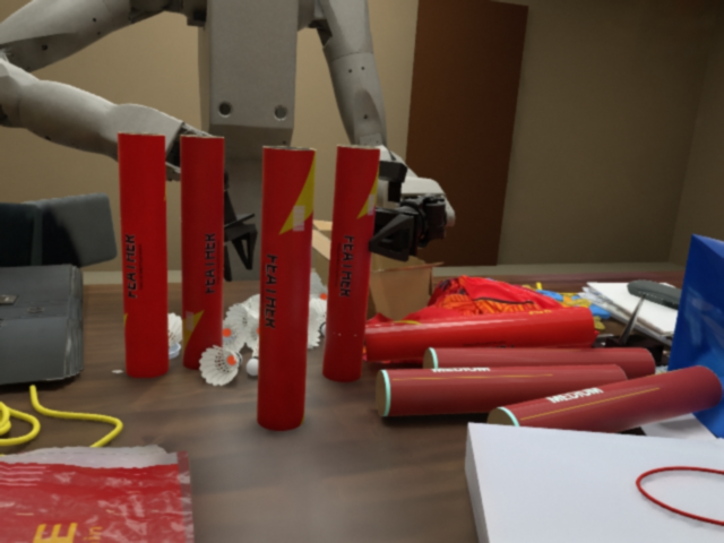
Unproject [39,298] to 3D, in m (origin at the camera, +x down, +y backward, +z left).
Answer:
(0.048, -1.073, 0.584)

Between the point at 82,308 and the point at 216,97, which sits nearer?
the point at 82,308

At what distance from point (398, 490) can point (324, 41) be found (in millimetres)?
1149

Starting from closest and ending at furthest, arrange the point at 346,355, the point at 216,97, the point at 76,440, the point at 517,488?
the point at 517,488 → the point at 76,440 → the point at 346,355 → the point at 216,97

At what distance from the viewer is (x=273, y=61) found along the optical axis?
1.273 m

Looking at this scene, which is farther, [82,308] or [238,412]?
[82,308]

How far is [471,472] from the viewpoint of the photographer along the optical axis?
1.921ft

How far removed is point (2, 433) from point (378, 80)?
1.078 m

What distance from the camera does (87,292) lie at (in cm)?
119.2

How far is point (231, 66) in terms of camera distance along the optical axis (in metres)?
1.249

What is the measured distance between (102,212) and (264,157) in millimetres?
1372

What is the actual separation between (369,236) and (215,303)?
243 millimetres

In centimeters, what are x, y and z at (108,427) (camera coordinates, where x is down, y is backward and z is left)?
(18.3, -70.0, 29.9)

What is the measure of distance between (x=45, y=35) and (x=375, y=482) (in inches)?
40.70

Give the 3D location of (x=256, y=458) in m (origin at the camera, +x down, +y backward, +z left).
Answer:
(0.207, -0.656, 0.117)

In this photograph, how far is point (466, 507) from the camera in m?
0.596

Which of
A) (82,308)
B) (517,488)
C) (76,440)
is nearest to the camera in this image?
(517,488)

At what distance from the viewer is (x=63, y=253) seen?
1.741 meters

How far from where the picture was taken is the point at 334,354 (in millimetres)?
851

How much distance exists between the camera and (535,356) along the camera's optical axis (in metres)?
0.854

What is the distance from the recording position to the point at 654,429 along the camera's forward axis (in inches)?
30.57

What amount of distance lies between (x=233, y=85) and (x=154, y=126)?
0.302 m

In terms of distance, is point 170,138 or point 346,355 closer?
point 346,355
